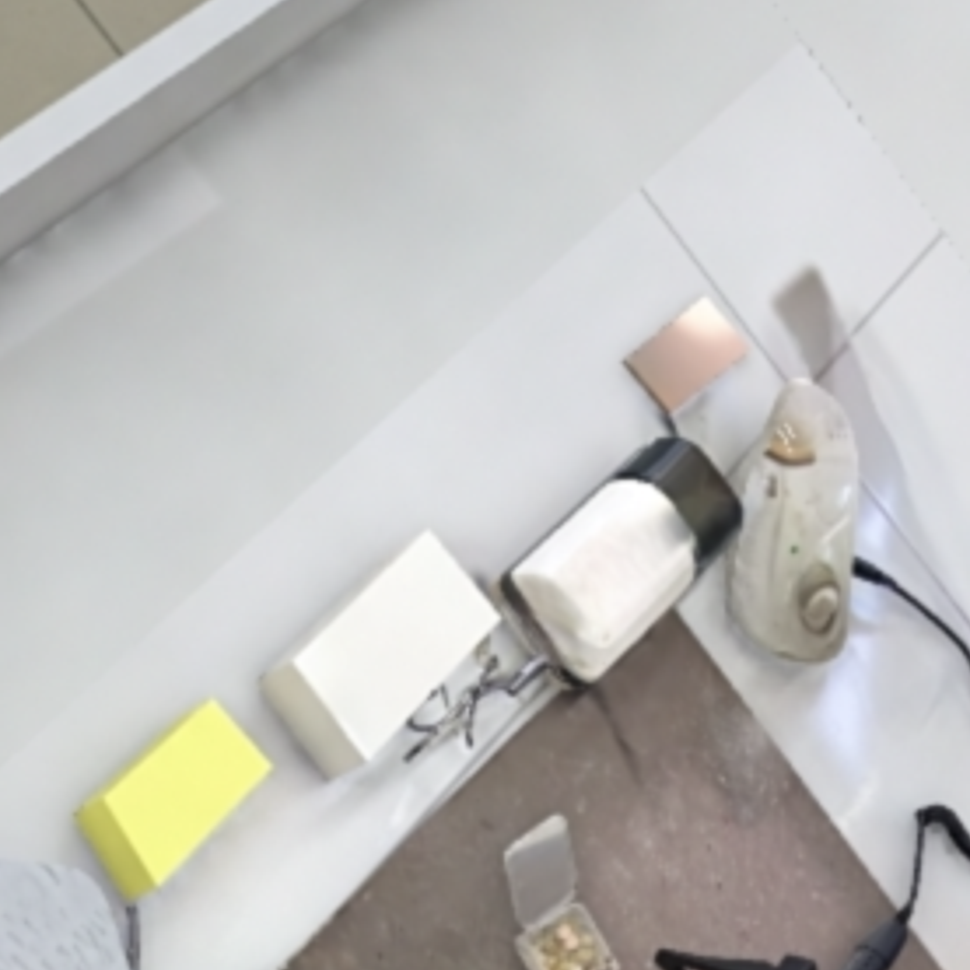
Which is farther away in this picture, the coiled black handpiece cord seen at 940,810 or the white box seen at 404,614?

The coiled black handpiece cord

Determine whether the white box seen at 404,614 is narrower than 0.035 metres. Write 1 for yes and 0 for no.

0

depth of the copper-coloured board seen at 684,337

1.9 metres

